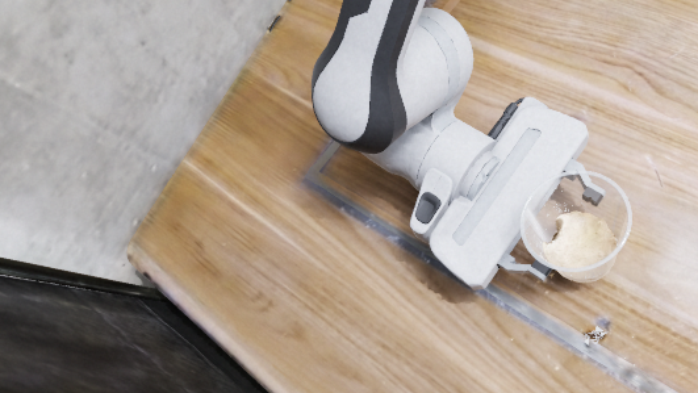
[request] How wide is the clear cup located at [536, 210] from the gripper's point of view (inches)? Answer in JSON.
[reply] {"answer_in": 3.7}
[request] Estimate the distance from the camera to the clear cup located at [536, 210]. Give it in inches. Answer in JSON.
[reply] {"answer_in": 21.9}
